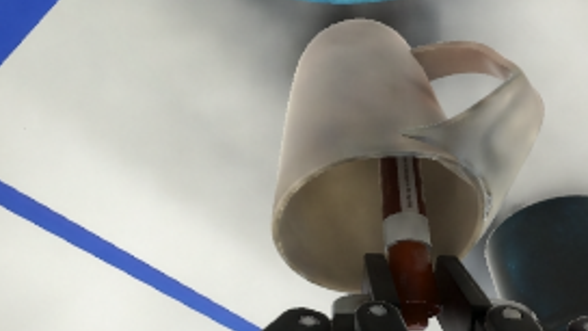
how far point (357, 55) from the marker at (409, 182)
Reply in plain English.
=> Just about 0.058 m.
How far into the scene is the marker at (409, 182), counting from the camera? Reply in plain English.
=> Maybe 0.177 m.
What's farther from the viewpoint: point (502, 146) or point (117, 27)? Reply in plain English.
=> Point (117, 27) is further.
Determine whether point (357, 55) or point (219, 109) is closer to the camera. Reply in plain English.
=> Going with point (357, 55).
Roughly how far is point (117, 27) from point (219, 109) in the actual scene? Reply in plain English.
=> Around 0.065 m, point to point.
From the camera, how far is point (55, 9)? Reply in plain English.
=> About 0.225 m from the camera.
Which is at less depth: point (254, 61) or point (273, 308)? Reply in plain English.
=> Point (254, 61), I think.
